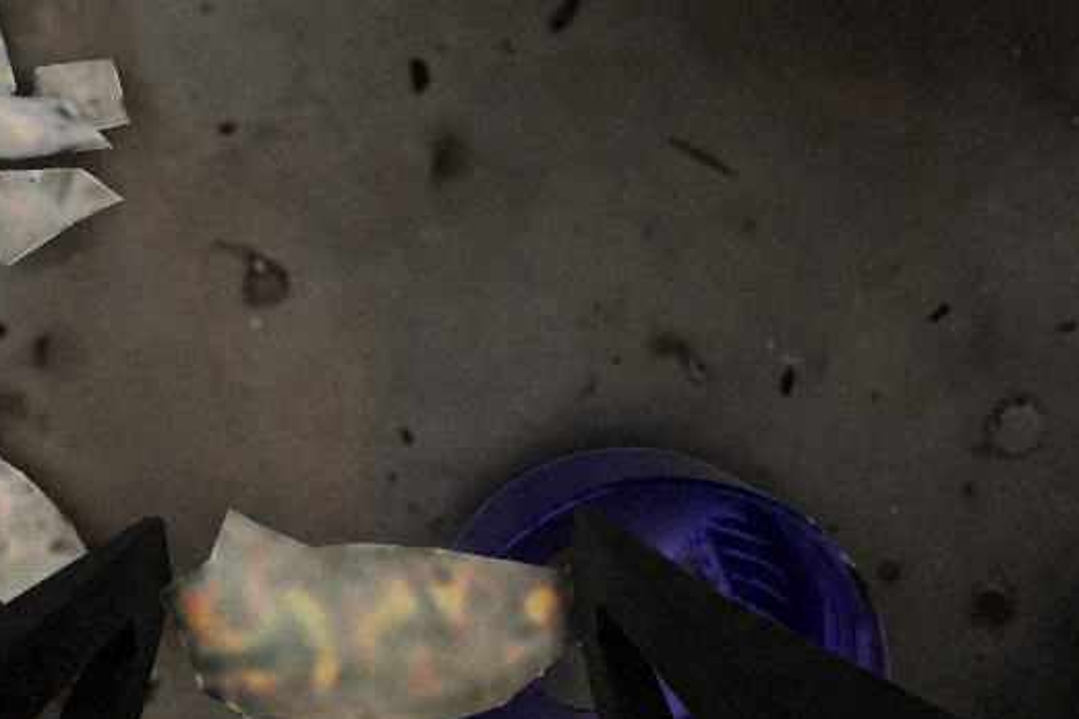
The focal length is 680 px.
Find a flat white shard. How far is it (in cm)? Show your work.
Location: (30, 202)
Endpoints: (25, 170), (61, 232)
Size in the image = sqrt((61 - 25)^2 + (232 - 170)^2) = 72 px
Real size ≈ 1.6 cm
Depth = focal length * real size / size in the image = 680 * 1.6 / 72 = 15.1 cm
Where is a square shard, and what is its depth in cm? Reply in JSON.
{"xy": [94, 77], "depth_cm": 15.5}
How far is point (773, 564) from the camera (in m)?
0.177
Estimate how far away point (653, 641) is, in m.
0.078
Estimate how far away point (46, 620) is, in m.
0.071
